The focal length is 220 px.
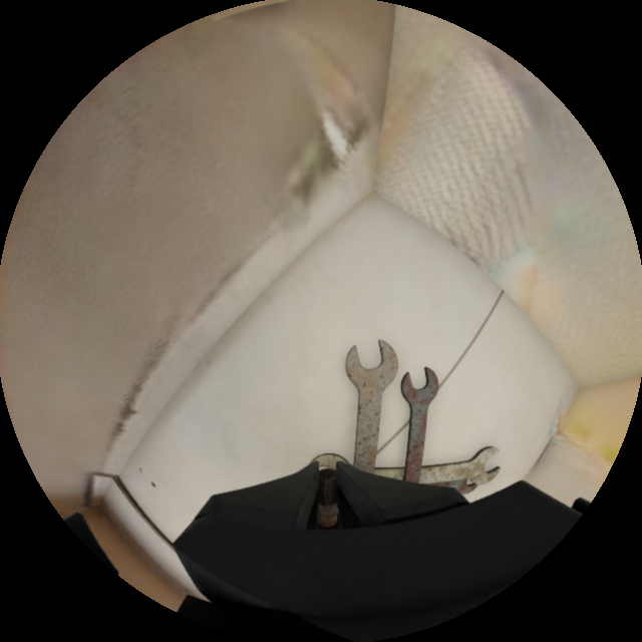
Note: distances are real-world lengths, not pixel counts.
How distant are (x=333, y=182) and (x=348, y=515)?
16.9 cm

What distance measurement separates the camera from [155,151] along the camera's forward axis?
48 millimetres

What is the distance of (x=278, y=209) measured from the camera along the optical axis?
10.6 cm

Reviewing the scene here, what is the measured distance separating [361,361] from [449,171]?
0.126 meters

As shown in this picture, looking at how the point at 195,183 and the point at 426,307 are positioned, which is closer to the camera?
the point at 195,183

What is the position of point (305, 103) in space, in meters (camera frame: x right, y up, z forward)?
(-0.007, 0.094, 0.064)

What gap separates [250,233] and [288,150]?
46 millimetres

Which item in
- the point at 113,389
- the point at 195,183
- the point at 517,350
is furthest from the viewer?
the point at 517,350

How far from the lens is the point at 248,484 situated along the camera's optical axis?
121 millimetres

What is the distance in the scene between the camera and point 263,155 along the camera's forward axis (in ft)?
0.253

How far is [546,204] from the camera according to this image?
62 millimetres

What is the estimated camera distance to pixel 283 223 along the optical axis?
0.115 meters

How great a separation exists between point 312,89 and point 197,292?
114 millimetres

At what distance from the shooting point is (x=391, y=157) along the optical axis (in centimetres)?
11.2

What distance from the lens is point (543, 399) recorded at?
0.349ft

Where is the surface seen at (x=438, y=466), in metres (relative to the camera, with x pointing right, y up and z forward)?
(0.074, -0.092, 0.106)

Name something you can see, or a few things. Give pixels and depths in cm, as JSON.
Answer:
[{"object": "rusty brown wrench", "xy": [414, 447], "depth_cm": 10.9}]

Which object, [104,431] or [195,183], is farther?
[104,431]
